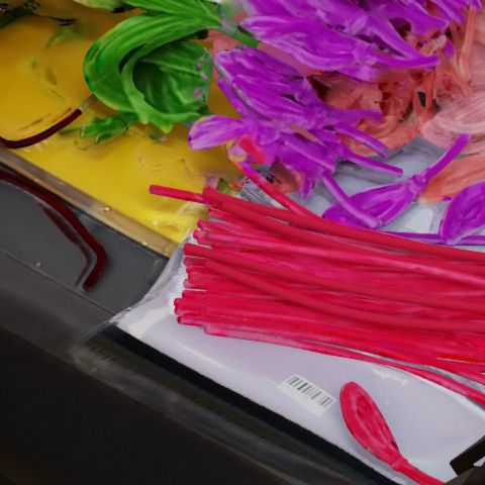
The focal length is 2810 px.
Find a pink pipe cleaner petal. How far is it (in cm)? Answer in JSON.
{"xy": [368, 424], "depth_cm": 192.2}
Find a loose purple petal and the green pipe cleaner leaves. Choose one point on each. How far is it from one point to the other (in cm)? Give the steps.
Loose purple petal: at (469, 219), depth ~ 203.7 cm
Green pipe cleaner leaves: at (143, 74), depth ~ 208.8 cm
Offset in the image plane ~ 26.3 cm
Depth offset = 208.8 - 203.7 = 5.1 cm
Straight-line distance = sqrt(offset in the image plane**2 + depth offset**2) = sqrt(26.3**2 + 5.1**2) = 26.8 cm
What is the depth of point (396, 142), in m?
2.07
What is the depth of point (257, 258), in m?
2.01
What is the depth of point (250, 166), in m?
2.03
